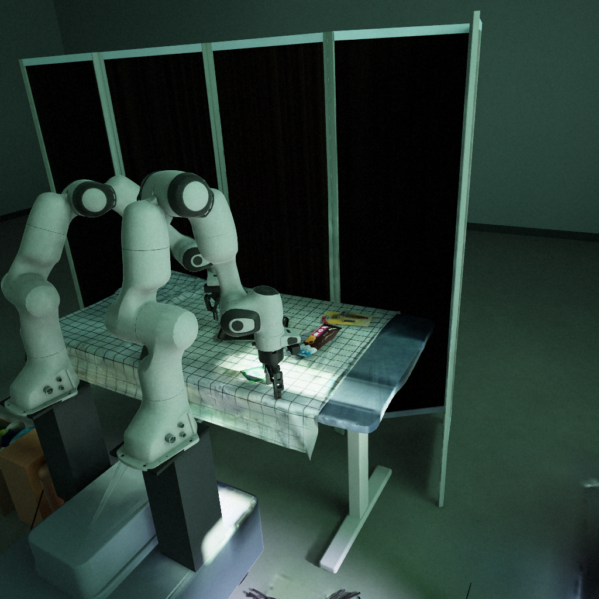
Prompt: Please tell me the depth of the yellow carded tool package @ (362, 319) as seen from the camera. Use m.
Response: 1.99m.

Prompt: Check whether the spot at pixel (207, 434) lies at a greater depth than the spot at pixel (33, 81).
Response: Nope.

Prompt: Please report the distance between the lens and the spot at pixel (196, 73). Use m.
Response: 2.12m.

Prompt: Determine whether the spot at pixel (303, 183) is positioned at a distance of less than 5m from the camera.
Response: Yep.

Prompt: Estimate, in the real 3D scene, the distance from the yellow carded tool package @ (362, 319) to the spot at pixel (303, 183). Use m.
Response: 0.61m.

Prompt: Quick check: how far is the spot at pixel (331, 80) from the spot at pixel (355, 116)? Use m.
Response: 0.16m.

